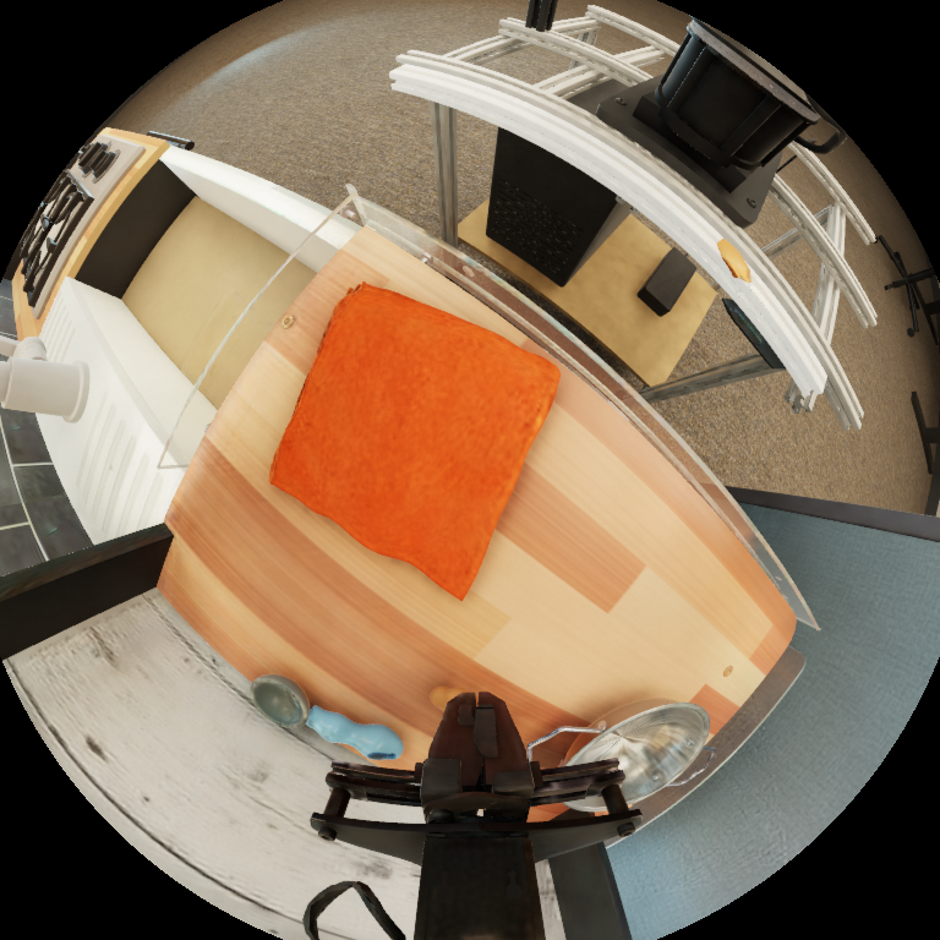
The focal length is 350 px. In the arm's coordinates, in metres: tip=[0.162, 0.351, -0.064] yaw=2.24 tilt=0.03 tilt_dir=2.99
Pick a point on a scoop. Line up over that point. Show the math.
Scoop: at (290, 704)
Spot straight below the gripper: (474, 670)
Gap right in the image ≈ -0.104 m
Gap up in the image ≈ -0.034 m
Image right, in the arm's axes = (cos(yaw), sin(yaw)) = (cos(2.24), sin(2.24)) = (-0.620, 0.784)
Image up, in the arm's axes = (-sin(yaw), cos(yaw)) = (-0.784, -0.620)
Move = gap right × image right + gap up × image up = -0.104 × (-0.620, 0.784) + (-0.034) × (-0.784, -0.620) = (0.091, -0.060) m
Target = tip + move = (0.162, 0.351) + (0.091, -0.060) = (0.253, 0.291) m
Distance to move = √(0.091² + (-0.060)²) = 0.109 m
Lined up already (within 0.02 m)? 0.109 ≥ 0.02, so no
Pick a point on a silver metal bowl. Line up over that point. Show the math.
Silver metal bowl: at (651, 726)
Spot straight below the gripper: (474, 670)
Gap right in the image ≈ 0.116 m
Gap up in the image ≈ -0.065 m
Image right, in the arm's axes = (cos(yaw), sin(yaw)) = (cos(2.24), sin(2.24)) = (-0.620, 0.784)
Image up, in the arm's axes = (-sin(yaw), cos(yaw)) = (-0.784, -0.620)
Move = gap right × image right + gap up × image up = 0.116 × (-0.620, 0.784) + (-0.065) × (-0.784, -0.620) = (-0.021, 0.131) m
Target = tip + move = (0.162, 0.351) + (-0.021, 0.131) = (0.141, 0.482) m
Distance to move = √((-0.021)² + 0.131²) = 0.133 m
Lined up already (within 0.02 m)? 0.133 ≥ 0.02, so no
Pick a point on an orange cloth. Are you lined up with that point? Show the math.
Orange cloth: at (409, 420)
Spot straight below the gripper: (474, 670)
Gap right in the image ≈ -0.028 m
Gap up in the image ≈ 0.121 m
Image right, in the arm's axes = (cos(yaw), sin(yaw)) = (cos(2.24), sin(2.24)) = (-0.620, 0.784)
Image up, in the arm's axes = (-sin(yaw), cos(yaw)) = (-0.784, -0.620)
Move = gap right × image right + gap up × image up = -0.028 × (-0.620, 0.784) + 0.121 × (-0.784, -0.620) = (-0.078, -0.097) m
Target = tip + move = (0.162, 0.351) + (-0.078, -0.097) = (0.084, 0.254) m
Distance to move = √((-0.078)² + (-0.097)²) = 0.124 m
Lined up (within 0.02 m)? 0.124 ≥ 0.02, so no
